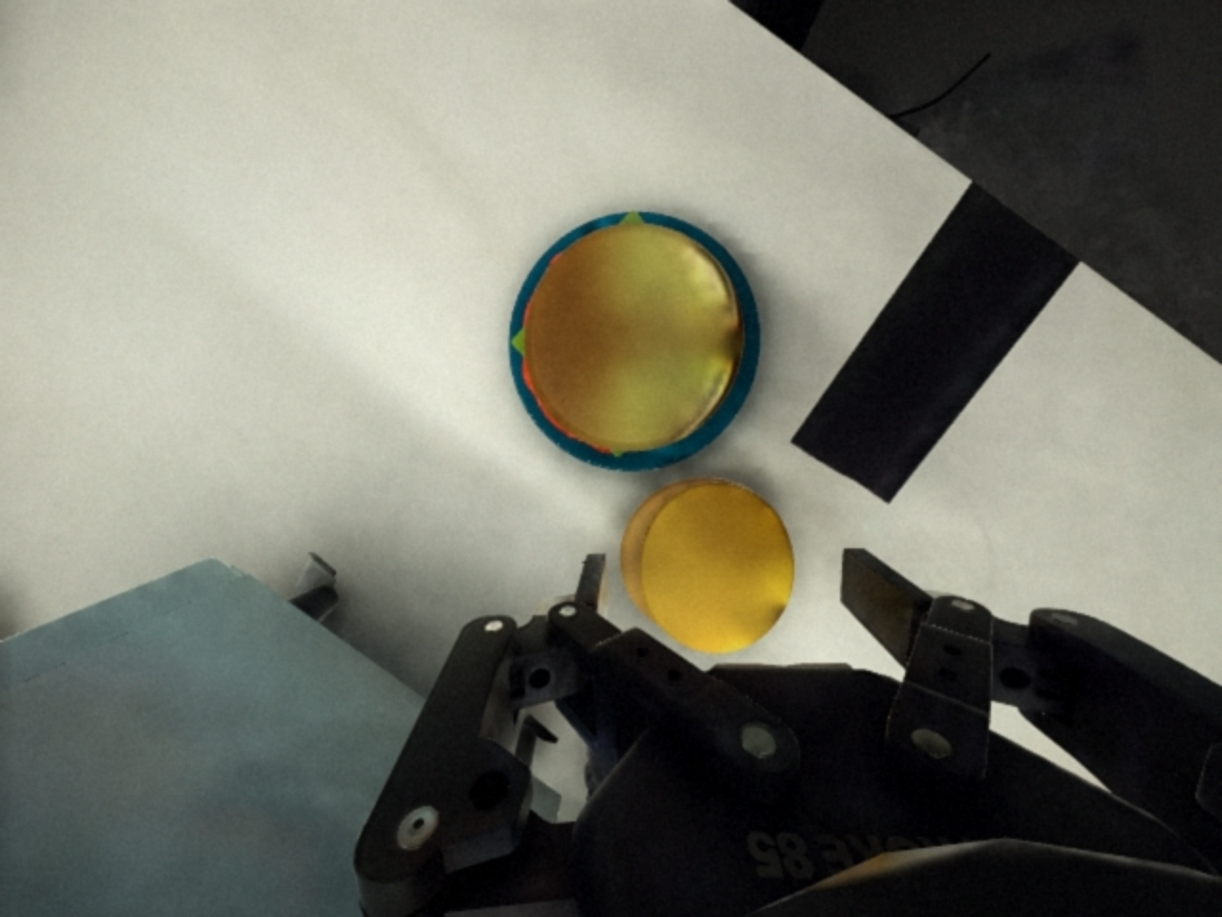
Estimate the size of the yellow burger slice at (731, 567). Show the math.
Physical size ≈ 5.9 cm
Edge pixels: (640, 567), (793, 567)
Size in pixels = 793 - 640 = 153 px
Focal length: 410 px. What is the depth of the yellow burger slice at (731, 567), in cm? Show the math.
Distance from the camera = focal length * physical size / size in pixels = 410 * 5.9 / 153 = 15.8 cm
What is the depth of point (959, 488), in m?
0.169
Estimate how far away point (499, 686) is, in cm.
8.7
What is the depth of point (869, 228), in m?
0.154
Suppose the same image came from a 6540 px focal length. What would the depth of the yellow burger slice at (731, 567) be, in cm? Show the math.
Distance from the camera = focal length * physical size / size in pixels = 6540 * 5.9 / 153 = 252.2 cm
